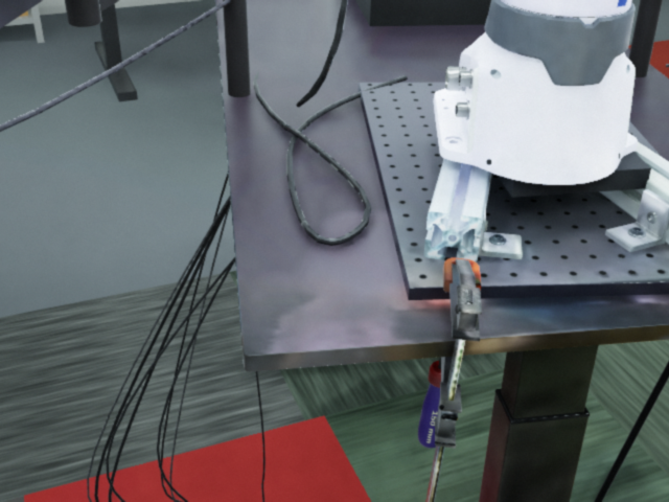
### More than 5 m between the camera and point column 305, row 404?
no

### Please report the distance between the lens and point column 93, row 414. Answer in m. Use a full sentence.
Point column 93, row 414 lies at roughly 1.81 m from the camera.

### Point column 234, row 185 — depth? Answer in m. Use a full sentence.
In this image, the depth of point column 234, row 185 is roughly 0.86 m.

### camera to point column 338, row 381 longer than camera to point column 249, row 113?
yes

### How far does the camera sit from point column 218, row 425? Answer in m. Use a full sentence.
Point column 218, row 425 lies at roughly 1.78 m from the camera.

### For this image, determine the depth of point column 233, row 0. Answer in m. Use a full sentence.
The distance from the camera to point column 233, row 0 is 0.99 m.

